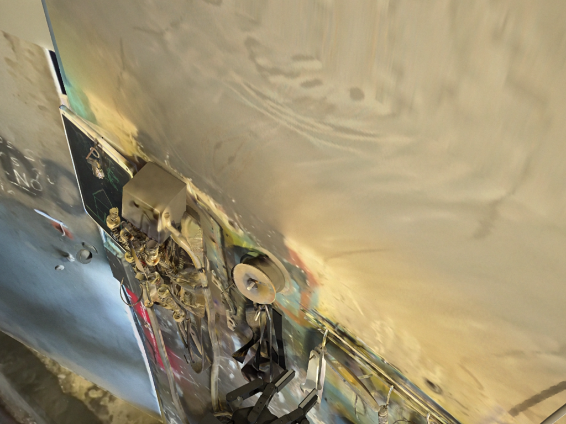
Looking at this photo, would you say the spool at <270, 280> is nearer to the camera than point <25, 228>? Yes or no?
Yes.
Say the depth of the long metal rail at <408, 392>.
~117 cm.
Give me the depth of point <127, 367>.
~242 cm.
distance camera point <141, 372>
~239 cm.
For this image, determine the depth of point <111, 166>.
~139 cm.
